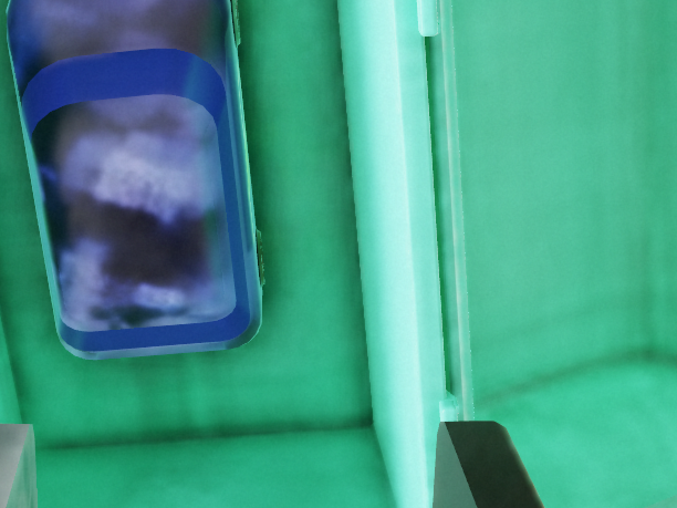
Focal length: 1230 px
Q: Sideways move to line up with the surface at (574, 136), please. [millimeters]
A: About 59 mm to the right.
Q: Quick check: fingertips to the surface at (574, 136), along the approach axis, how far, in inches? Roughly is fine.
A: I'd say 4 in.
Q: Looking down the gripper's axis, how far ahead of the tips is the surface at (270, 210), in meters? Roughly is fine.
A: 0.10 m forward.
